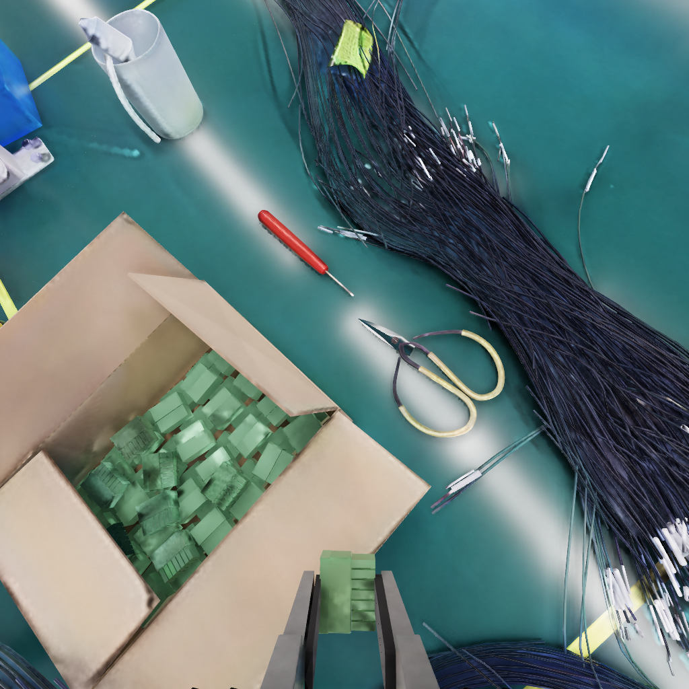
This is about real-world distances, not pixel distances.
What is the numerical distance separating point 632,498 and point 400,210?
262 millimetres

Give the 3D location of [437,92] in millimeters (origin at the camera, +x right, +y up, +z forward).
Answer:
(89, 239, 391)

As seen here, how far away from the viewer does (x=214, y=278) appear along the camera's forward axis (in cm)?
37.0

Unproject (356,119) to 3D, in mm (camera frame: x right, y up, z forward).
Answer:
(12, 208, 381)

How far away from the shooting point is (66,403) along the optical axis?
0.269 m

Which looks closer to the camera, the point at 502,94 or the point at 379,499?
the point at 379,499

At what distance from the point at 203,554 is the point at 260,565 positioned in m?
0.088

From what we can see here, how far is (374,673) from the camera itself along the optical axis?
27.1 centimetres

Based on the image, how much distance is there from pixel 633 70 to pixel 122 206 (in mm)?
492

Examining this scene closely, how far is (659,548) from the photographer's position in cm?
25.6

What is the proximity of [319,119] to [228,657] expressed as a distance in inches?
16.37

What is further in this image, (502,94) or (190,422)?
(502,94)

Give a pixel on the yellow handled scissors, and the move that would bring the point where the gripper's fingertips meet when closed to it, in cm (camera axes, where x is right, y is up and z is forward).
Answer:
(387, 336), offset (3.3, 10.1, 16.9)

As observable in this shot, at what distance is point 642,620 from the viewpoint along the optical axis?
10.20 inches

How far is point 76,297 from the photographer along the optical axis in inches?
9.57

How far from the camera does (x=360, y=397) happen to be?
1.058 feet

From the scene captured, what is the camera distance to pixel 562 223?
338 millimetres

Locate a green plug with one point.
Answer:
[344, 595]

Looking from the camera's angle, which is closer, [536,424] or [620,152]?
[536,424]
